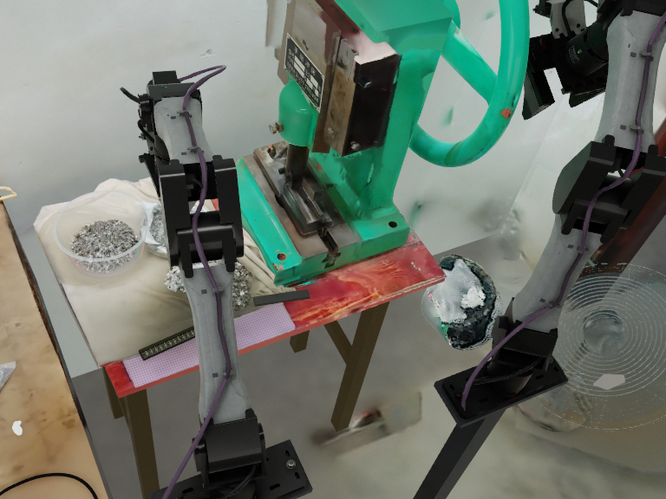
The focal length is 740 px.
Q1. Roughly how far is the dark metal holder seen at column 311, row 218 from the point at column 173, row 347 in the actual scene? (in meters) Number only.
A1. 0.306

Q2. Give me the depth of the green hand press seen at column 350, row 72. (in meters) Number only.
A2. 0.985

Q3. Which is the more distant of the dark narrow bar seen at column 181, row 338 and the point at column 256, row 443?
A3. dark narrow bar seen at column 181, row 338

